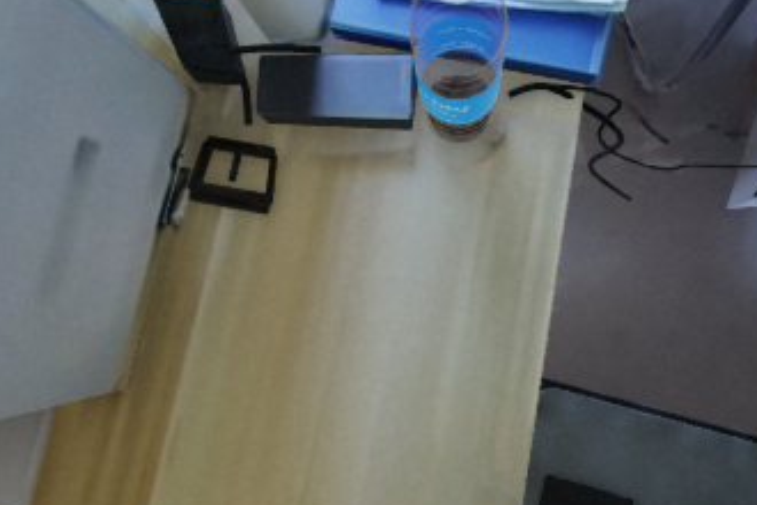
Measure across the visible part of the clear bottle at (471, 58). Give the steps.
Physical size ≈ 5.7 cm
Edge pixels: (412, 58), (504, 58)
Apparent size = 504 - 412 = 92 px
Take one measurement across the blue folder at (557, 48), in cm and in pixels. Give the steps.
Physical size ≈ 5.4 cm
Edge pixels: (555, 78), (561, 13)
Apparent size = sqrt((561 - 555)^2 + (78 - 13)^2) = 65 px
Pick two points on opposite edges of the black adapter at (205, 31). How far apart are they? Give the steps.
Physical size ≈ 5.5 cm
Edge pixels: (174, 45), (231, 20)
Apparent size = sqrt((231 - 174)^2 + (45 - 20)^2) = 62 px
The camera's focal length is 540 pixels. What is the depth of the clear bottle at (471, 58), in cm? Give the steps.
Depth = focal length * physical size / apparent size = 540 * 5.7 / 92 = 33.5 cm
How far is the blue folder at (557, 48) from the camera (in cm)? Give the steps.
Depth = focal length * physical size / apparent size = 540 * 5.4 / 65 = 44.9 cm
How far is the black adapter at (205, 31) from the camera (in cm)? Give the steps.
Depth = focal length * physical size / apparent size = 540 * 5.5 / 62 = 47.9 cm
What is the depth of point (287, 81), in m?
0.463
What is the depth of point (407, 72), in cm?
45.6
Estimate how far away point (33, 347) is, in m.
0.349
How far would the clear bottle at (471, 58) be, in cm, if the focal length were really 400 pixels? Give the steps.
Depth = focal length * physical size / apparent size = 400 * 5.7 / 92 = 24.8 cm
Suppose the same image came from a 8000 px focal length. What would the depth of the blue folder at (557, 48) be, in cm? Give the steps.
Depth = focal length * physical size / apparent size = 8000 * 5.4 / 65 = 664.6 cm
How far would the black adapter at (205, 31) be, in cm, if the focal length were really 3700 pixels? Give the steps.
Depth = focal length * physical size / apparent size = 3700 * 5.5 / 62 = 328.2 cm
